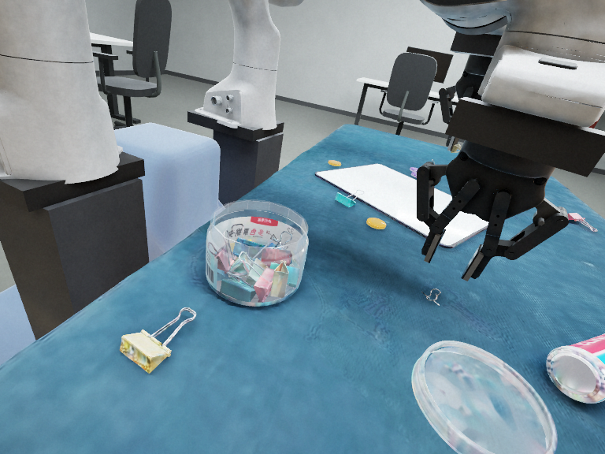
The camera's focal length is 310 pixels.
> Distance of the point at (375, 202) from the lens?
around 56.6 centimetres
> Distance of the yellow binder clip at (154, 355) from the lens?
around 22.8 centimetres
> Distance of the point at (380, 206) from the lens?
around 55.4 centimetres
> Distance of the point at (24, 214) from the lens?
around 41.2 centimetres
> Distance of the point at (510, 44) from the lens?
around 23.2 centimetres
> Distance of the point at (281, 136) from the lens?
around 91.0 centimetres
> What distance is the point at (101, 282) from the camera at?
around 49.5 centimetres
